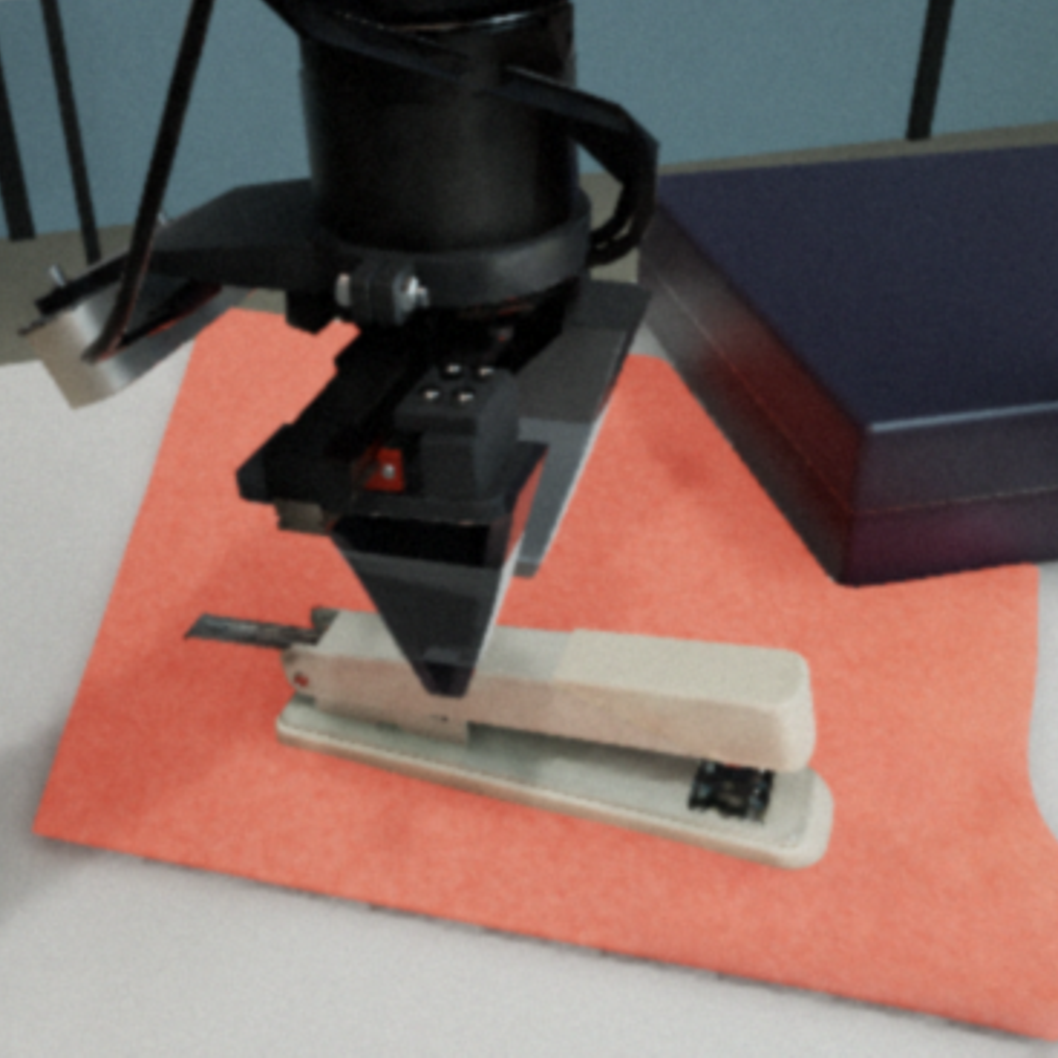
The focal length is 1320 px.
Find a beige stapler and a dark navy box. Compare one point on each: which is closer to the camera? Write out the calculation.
Beige stapler: at (606, 693), depth ≈ 35.3 cm
Dark navy box: at (1010, 376), depth ≈ 45.6 cm
Depths: 35.3 < 45.6
Closer to the camera: beige stapler
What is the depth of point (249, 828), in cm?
36.7
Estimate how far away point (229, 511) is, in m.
0.501
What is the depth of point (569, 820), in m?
0.370
